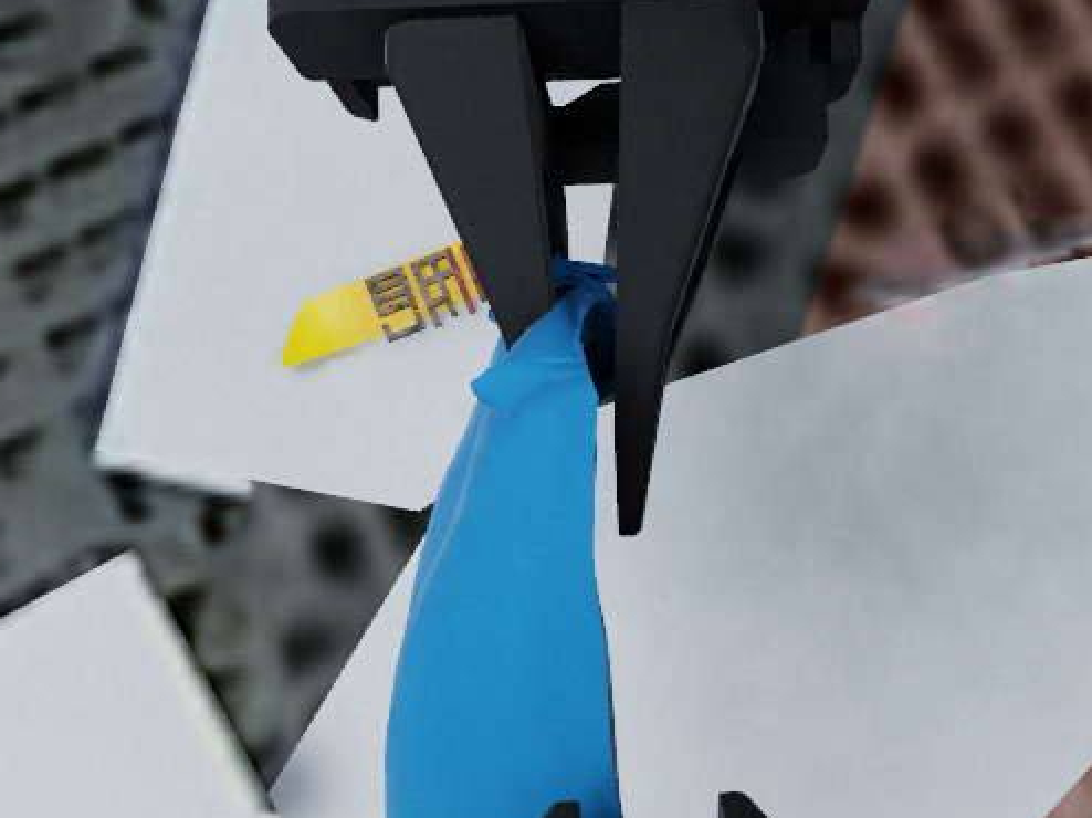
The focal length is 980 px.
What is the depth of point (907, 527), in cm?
37.0
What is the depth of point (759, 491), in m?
0.372
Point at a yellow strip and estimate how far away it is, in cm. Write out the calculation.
Position in the image: (399, 284)
Endpoints: (363, 278), (387, 340)
Apparent size = sqrt((387 - 363)^2 + (340 - 278)^2) = 66 px
Real size ≈ 2.6 cm
Distance = focal length * real size / apparent size = 980 * 2.6 / 66 = 38.6 cm
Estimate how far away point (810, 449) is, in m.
0.373
